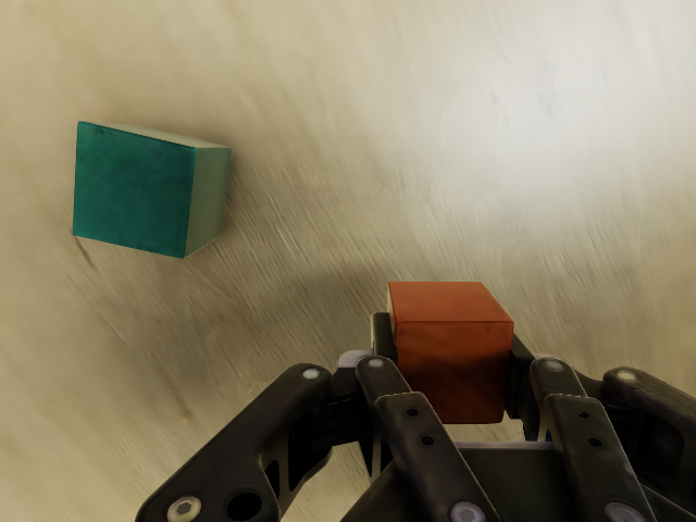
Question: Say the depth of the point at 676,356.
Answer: 24.7 centimetres

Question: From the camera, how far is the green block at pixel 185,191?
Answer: 18.6 centimetres

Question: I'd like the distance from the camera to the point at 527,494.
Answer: 7.9 centimetres

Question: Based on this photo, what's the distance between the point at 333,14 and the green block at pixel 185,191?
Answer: 11.4 centimetres

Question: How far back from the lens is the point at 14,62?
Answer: 22.6 centimetres

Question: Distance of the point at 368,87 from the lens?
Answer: 21.8 centimetres

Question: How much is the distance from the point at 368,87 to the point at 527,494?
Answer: 19.4 centimetres

